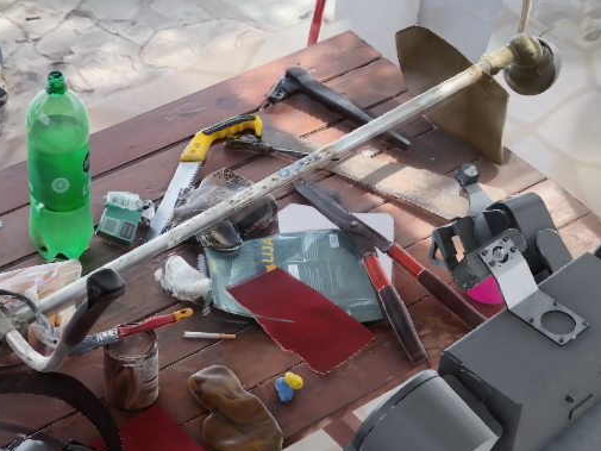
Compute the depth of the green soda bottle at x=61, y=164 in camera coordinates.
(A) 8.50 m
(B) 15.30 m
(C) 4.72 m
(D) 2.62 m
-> (D)
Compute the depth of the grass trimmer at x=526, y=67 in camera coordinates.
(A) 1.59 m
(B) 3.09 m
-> (B)
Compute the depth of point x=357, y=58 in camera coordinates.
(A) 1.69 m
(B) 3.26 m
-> (B)
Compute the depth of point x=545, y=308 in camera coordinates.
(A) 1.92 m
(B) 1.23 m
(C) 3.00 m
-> (A)
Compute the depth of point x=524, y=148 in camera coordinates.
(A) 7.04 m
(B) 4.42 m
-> (B)
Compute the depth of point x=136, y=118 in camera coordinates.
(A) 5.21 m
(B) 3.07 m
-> (B)
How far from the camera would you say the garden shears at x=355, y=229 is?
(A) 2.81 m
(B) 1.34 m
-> (A)
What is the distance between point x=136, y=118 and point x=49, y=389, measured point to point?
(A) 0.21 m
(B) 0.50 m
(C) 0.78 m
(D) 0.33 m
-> (C)
